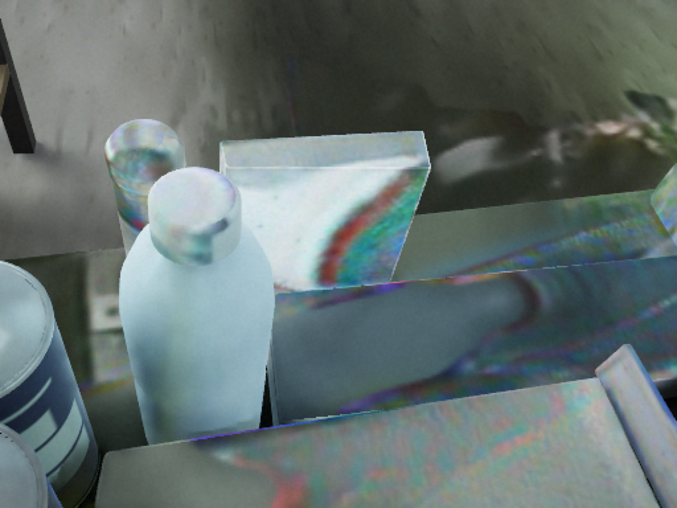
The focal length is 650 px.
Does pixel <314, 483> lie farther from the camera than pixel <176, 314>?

yes

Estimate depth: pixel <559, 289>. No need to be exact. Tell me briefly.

Looks like 17 inches.

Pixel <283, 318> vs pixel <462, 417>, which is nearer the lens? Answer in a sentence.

Pretty sure it's pixel <462, 417>.

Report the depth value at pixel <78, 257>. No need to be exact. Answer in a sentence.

I'd say 17 inches.

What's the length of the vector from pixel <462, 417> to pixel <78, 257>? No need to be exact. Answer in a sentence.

It comes to 11 inches.

